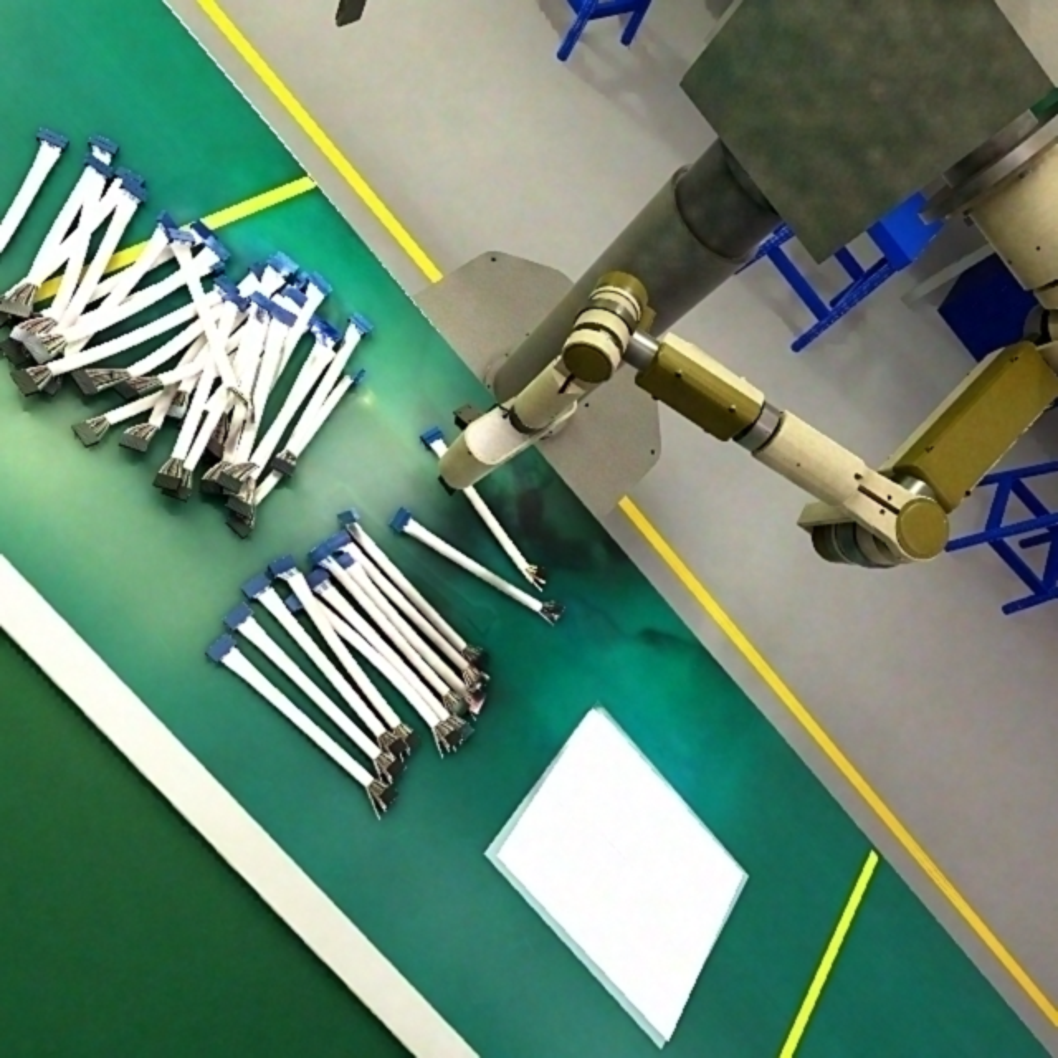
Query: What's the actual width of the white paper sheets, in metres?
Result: 0.305
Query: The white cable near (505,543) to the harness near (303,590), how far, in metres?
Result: 0.255
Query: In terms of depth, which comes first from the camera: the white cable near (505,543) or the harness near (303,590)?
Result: harness
